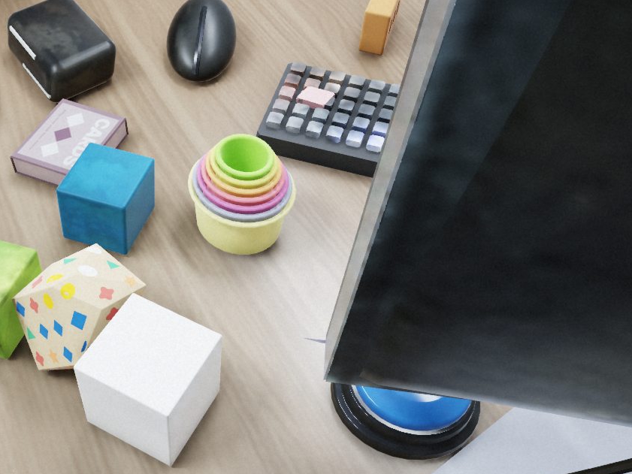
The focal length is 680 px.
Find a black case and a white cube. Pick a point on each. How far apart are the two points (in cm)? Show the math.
Black case: at (48, 32), depth ≈ 62.3 cm
White cube: at (131, 367), depth ≈ 38.9 cm
Offset across the image ≈ 31.0 cm
Depth offset = 62.3 - 38.9 = 23.4 cm
Straight-line distance = sqrt(offset across the image^2 + depth offset^2) = sqrt(31.0^2 + 23.4^2) = 38.8 cm
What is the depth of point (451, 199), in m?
0.202
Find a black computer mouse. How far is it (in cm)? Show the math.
Location: (192, 47)
Edges: (166, 37), (236, 37)
Span in the image = 236 - 166 = 70 px
Actual span ≈ 6.7 cm
Depth = focal length * actual span / span in the image = 680 * 6.7 / 70 = 65.1 cm
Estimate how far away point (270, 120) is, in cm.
58.0
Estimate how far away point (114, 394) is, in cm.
38.7
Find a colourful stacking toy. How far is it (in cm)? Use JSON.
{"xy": [237, 232], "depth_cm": 49.9}
